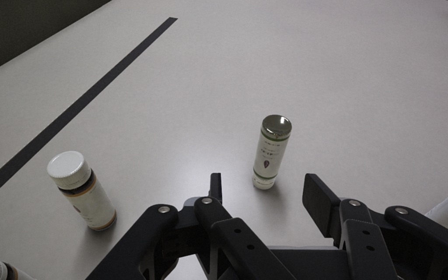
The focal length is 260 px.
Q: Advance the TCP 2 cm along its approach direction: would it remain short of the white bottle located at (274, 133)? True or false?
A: True
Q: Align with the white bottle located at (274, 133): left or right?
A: right
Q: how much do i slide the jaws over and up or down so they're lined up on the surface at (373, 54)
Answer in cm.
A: 24.5 to the right / 9.7 up
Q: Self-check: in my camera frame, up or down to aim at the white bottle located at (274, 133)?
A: up
